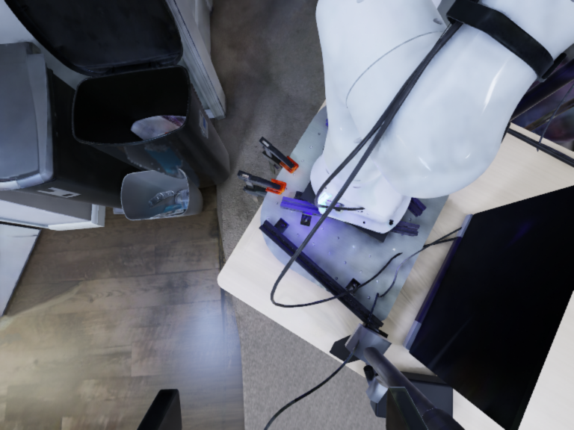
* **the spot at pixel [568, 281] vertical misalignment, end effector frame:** down 3 centimeters
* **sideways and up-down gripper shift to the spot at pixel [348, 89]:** right 6 centimeters; up 18 centimeters
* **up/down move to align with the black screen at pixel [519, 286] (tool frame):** down 6 centimeters
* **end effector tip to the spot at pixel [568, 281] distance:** 38 centimeters
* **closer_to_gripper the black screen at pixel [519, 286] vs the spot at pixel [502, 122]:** the spot at pixel [502, 122]
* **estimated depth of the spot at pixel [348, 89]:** 27 centimeters
